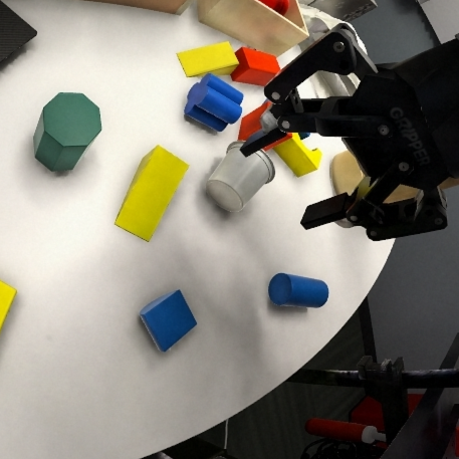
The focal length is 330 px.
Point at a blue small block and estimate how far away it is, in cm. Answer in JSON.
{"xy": [168, 326], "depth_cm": 21.1}
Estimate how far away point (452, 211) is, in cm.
136.0
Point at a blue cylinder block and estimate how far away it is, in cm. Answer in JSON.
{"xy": [302, 292], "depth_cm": 29.9}
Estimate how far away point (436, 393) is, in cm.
23.8
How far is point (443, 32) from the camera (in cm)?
122.9
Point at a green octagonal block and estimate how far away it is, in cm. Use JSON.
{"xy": [72, 138], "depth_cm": 17.1}
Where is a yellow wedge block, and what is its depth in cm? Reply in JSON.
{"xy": [142, 197], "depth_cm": 22.8}
